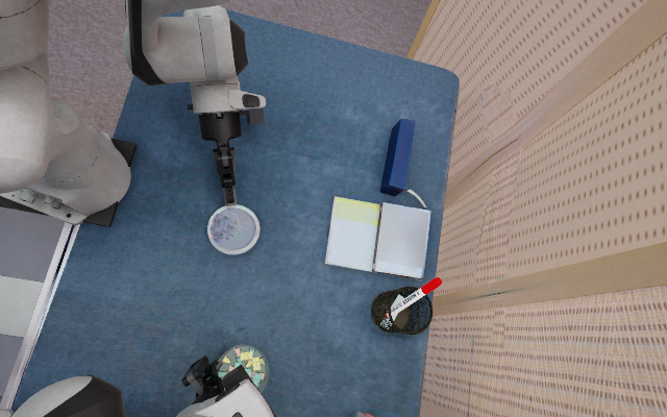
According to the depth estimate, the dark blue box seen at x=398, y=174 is 0.885 m from the camera.
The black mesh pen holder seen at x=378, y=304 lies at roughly 0.855 m from the camera.
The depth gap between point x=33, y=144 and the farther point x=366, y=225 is 0.426 m.
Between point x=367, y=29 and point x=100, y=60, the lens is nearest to point x=100, y=60.
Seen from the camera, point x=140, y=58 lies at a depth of 0.604 m.
